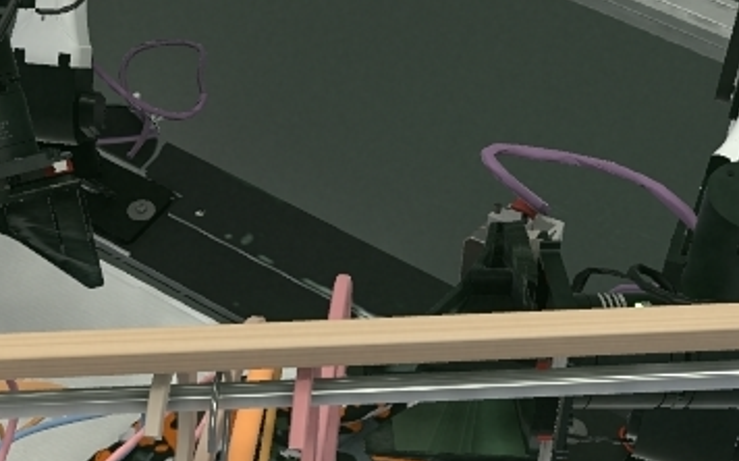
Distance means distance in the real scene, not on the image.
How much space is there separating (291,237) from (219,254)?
0.066 meters

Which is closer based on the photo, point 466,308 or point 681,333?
point 681,333

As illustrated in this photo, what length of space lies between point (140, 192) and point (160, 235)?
0.050m

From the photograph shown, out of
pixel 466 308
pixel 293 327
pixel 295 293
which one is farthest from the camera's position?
pixel 295 293

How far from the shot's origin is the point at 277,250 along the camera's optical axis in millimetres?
1390

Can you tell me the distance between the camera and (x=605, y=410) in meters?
1.271

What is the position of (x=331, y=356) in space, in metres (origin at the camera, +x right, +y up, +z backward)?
(-0.014, -0.047, -0.582)

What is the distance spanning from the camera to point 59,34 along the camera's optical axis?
131.6cm

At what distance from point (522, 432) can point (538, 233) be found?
0.332 feet

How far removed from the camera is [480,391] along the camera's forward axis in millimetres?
608

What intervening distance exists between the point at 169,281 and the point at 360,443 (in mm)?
241

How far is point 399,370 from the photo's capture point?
0.723 m

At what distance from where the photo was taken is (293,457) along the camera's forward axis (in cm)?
123.9

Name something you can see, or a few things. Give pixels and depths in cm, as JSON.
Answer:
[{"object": "pink hanger", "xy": [304, 435], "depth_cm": 58.5}]

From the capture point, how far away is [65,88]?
1.317 m

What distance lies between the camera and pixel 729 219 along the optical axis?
71.7 cm

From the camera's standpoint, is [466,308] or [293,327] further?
[466,308]

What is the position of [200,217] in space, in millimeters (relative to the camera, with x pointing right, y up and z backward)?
(-153, 12, -1414)
